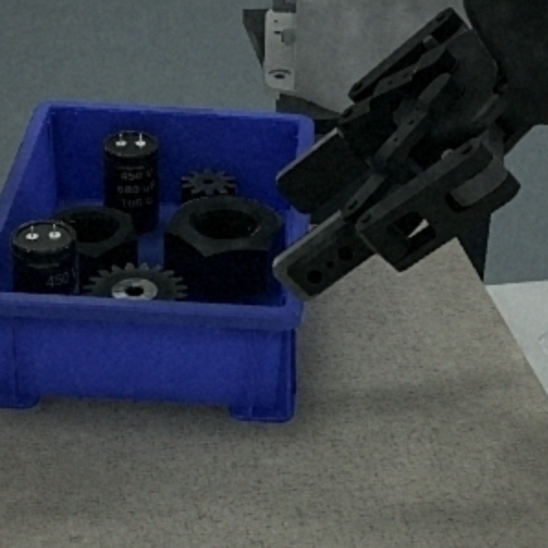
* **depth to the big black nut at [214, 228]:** 32.9 inches
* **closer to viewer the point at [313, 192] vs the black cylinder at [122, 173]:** The point at [313, 192]
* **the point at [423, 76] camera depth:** 25.5 inches
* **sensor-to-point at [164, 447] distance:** 28.2 inches
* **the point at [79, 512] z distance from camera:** 26.7 inches
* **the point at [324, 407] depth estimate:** 29.3 inches
